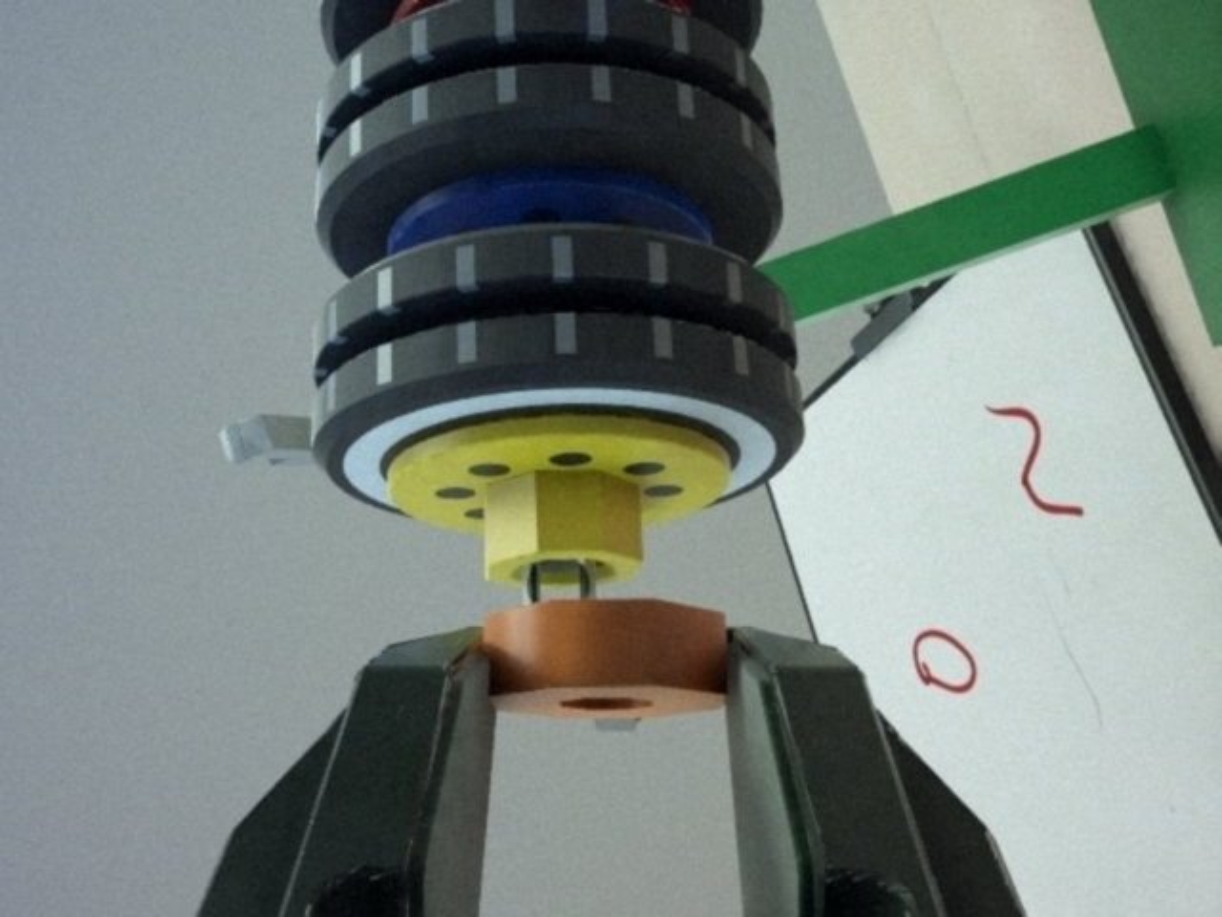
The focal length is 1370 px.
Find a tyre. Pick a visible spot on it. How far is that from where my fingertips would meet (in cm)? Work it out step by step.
Where the fingertips would meet: at (611, 648), depth ≈ 14.1 cm
Tyre: at (648, 92), depth ≈ 18.4 cm
Ahead = object depth - fingertip depth = 18.4 - 14.1 = 4.3 cm
Right of the fingertips ≈ 0.5 cm
Down from the fingertips ≈ -6.9 cm
Total distance = √(ahead² + right² + down²) = √(4.3² + 0.5² + (-6.9)²) = 8.1 cm
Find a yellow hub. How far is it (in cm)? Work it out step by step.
Pixel: (562, 511)
Edge pixels: (395, 504), (717, 496)
Span in pixels = √((717 - 395)² + (504 - 496)²) = 322 px
Actual span ≈ 4.8 cm
Depth = focal length × actual span / span in pixels = 1370 × 4.8 / 322 = 20.4 cm
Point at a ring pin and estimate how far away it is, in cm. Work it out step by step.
Pixel: (636, 637)
Edge pixels: (488, 664), (727, 664)
Span in pixels = 727 - 488 = 239 px
Actual span ≈ 2.2 cm
Depth = focal length × actual span / span in pixels = 1370 × 2.2 / 239 = 12.6 cm
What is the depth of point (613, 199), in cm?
19.3
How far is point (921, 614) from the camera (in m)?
0.50
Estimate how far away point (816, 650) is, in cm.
12.0
